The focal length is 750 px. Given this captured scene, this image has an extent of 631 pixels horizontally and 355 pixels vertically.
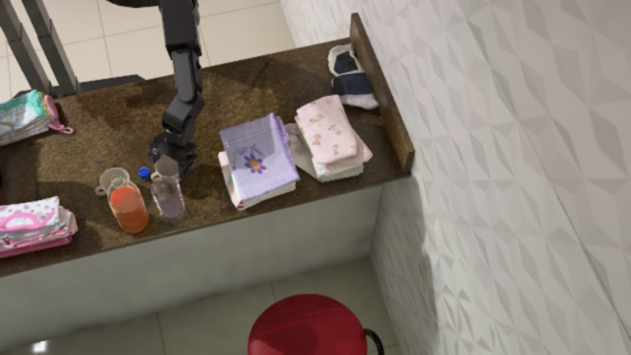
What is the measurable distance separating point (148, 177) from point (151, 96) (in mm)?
291

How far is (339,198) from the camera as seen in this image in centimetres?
249.7

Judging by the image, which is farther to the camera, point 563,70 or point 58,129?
point 58,129

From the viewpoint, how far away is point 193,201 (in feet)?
6.774

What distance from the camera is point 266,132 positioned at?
6.707 feet

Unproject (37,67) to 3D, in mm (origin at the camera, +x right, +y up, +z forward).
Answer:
(-950, 376, 2550)

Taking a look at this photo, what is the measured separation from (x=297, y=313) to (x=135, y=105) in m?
0.790

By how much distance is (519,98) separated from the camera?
134.5cm

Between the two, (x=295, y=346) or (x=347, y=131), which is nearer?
(x=347, y=131)

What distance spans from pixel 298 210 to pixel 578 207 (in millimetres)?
1353

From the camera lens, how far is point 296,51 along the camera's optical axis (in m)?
2.342

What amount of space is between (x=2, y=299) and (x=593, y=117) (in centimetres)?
200.8

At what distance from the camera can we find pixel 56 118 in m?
2.179

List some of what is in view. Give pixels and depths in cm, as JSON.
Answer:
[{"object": "pink blanket", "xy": [318, 120], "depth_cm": 206.4}, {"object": "lavender embroidered towel", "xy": [245, 147], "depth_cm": 203.1}, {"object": "translucent container", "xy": [165, 198], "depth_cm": 204.2}, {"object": "orange soda bottle", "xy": [121, 197], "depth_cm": 185.8}]

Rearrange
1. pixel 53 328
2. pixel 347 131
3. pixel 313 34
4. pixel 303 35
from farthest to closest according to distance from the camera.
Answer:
pixel 303 35, pixel 313 34, pixel 53 328, pixel 347 131

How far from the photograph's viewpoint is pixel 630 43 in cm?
98.5

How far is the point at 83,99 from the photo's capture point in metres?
2.238

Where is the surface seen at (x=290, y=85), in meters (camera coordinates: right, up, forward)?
(-0.077, 0.281, 2.275)
